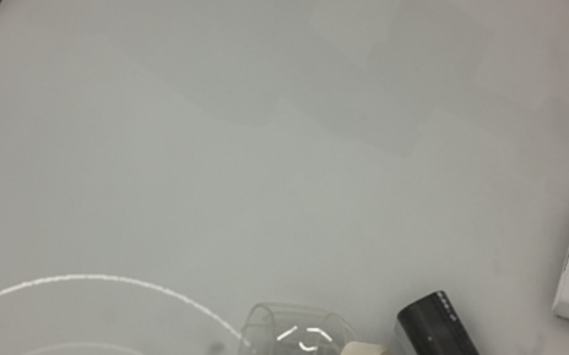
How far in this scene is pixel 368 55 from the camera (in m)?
0.67

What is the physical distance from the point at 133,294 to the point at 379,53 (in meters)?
0.14

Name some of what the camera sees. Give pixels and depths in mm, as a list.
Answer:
- black charger (423, 339): 596 mm

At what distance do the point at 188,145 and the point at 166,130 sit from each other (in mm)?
11

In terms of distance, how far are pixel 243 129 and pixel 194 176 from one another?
0.03 meters

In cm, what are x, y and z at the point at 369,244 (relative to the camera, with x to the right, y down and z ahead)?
(3.3, 2.6, 64.4)

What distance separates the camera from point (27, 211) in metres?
0.65

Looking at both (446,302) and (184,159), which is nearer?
(446,302)

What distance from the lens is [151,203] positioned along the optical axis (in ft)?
2.13

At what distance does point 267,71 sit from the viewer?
666 mm

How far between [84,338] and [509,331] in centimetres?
16.0

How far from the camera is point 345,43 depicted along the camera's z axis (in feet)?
2.20

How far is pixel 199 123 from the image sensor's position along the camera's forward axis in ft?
2.17

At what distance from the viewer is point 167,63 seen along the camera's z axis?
2.191ft

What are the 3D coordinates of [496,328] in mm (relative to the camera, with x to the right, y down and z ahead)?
(80, 57, 633)

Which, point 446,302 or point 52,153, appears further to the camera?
point 52,153

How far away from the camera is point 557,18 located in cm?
67.2
